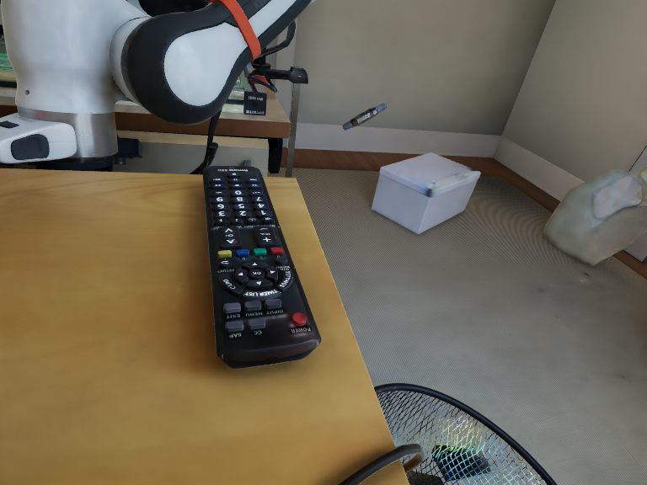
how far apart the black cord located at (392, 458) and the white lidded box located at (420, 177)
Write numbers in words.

one thousand seven hundred seventy-six millimetres

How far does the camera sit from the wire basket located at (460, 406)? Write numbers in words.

five hundred seventy-seven millimetres

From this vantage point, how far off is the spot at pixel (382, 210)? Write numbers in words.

one thousand nine hundred fifty-six millimetres

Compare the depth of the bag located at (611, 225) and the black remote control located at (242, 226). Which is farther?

the bag

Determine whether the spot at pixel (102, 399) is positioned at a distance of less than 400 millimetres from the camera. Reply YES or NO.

YES

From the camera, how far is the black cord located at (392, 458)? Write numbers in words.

one hundred fifty-six millimetres

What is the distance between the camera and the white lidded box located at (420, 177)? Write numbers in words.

one thousand eight hundred thirty millimetres

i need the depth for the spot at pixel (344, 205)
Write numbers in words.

two thousand millimetres

